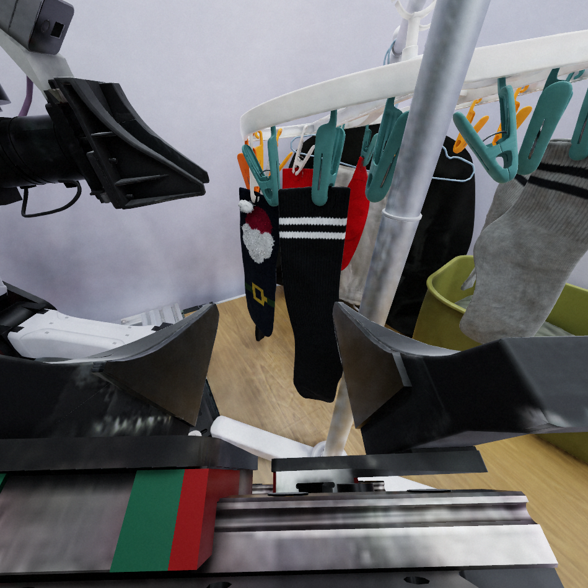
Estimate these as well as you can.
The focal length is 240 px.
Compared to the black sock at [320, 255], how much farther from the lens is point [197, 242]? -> 14.4 inches
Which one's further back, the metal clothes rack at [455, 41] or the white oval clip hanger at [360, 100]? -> the white oval clip hanger
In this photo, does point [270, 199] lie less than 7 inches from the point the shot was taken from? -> no
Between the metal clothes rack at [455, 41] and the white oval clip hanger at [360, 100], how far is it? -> 2.6 inches
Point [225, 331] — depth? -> 23.1 inches
